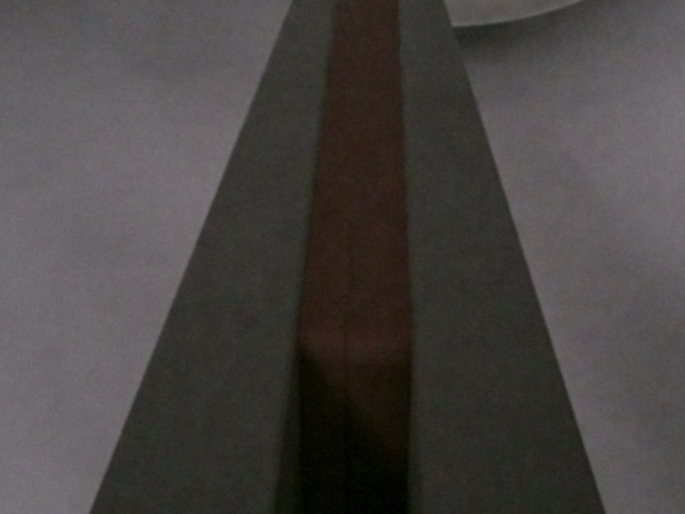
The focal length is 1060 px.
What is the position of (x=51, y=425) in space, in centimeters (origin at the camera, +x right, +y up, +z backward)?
(-5.5, -3.2, -19.9)

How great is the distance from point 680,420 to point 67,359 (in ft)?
0.38

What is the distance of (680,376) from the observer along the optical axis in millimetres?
199

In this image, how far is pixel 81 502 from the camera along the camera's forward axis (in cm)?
19.5

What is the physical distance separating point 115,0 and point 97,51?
0.041 ft

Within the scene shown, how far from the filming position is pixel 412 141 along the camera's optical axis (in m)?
0.06

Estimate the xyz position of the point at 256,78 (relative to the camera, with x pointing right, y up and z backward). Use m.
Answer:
(-0.018, 0.037, -0.221)

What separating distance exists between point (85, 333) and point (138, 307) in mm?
11

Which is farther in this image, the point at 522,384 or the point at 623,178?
the point at 623,178

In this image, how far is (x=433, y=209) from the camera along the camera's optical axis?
5.4 centimetres

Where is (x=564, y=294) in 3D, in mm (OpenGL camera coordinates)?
(43, -7, -205)

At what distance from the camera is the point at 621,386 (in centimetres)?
19.9

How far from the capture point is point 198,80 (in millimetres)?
221

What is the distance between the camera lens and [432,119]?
64 mm

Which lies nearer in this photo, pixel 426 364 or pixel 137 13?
pixel 426 364

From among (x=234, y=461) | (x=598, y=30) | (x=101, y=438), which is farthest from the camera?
(x=598, y=30)

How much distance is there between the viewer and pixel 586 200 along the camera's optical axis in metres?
0.21

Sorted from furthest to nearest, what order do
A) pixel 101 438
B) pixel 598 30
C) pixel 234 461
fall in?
pixel 598 30, pixel 101 438, pixel 234 461

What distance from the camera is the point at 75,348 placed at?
20.4 centimetres

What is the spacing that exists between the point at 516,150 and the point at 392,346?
0.571 feet

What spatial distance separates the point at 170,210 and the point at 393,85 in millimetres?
146

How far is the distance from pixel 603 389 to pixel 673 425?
15mm

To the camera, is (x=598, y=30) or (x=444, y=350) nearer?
(x=444, y=350)
